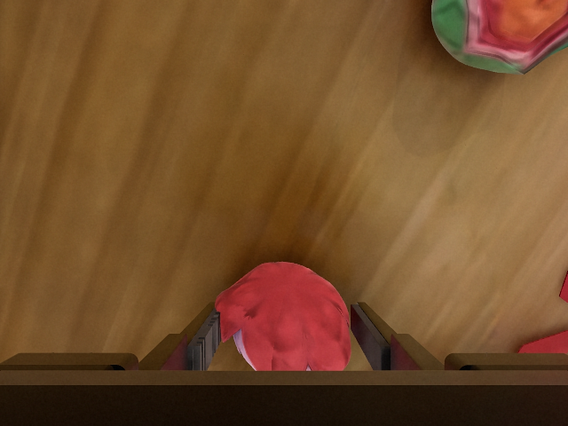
**Question:** How far does the hand need to go straight ahead to be even with the surface at 539,346, in m? Number only.
**Answer:** 0.025

**Question:** Where does the surface at 539,346 lie vertically with respect to the gripper's line of approach, according to the wrist camera, in m? Number only. Positive means up.
**Answer:** -0.022

**Question:** Is the surface at 539,346 positioned to the left or right of the gripper in this frame?
**Answer:** right

